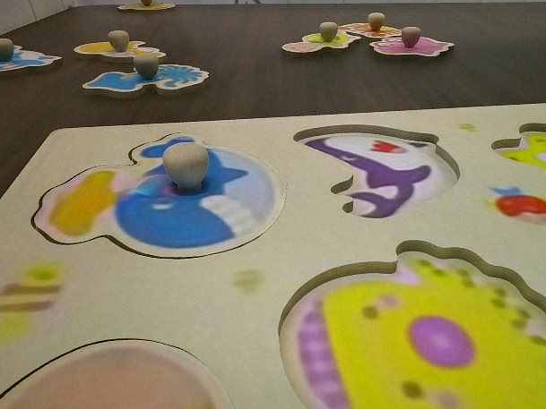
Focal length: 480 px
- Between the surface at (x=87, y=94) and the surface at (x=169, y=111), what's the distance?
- 0.054 m
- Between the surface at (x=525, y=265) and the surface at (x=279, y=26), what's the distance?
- 0.356 m
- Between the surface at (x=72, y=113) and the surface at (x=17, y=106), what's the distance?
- 0.031 m
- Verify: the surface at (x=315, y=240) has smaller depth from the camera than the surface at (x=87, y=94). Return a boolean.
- True
